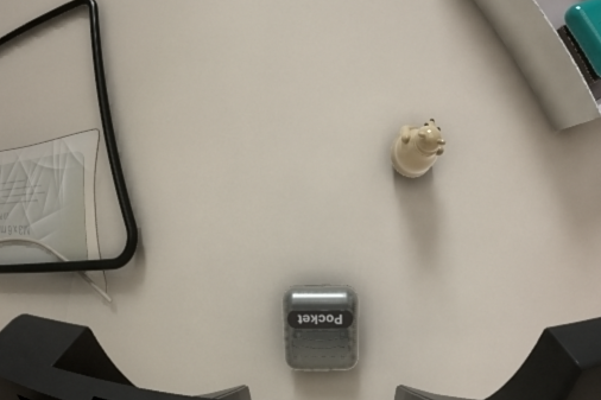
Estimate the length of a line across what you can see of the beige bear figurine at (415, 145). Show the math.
Physical size ≈ 2.3 cm
Endpoints: (400, 130), (433, 163)
Size in the image = √((433 - 400)² + (163 - 130)²) = 47 px
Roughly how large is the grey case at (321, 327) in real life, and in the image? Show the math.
Physical size ≈ 3.9 cm
Endpoints: (282, 327), (358, 327)
Size in the image = 358 - 282 = 76 px
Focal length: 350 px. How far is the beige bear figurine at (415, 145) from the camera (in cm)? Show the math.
Distance from the camera = focal length × physical size / size in the image = 350 × 2.3 / 47 = 17.1 cm
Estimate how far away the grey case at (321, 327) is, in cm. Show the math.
Distance from the camera = focal length × physical size / size in the image = 350 × 3.9 / 76 = 18.0 cm
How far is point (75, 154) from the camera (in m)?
0.20
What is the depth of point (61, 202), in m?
0.20
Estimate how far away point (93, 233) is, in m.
0.20
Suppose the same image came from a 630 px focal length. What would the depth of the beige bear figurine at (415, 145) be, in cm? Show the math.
Distance from the camera = focal length × physical size / size in the image = 630 × 2.3 / 47 = 30.8 cm
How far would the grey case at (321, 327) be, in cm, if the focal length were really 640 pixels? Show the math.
Distance from the camera = focal length × physical size / size in the image = 640 × 3.9 / 76 = 32.8 cm
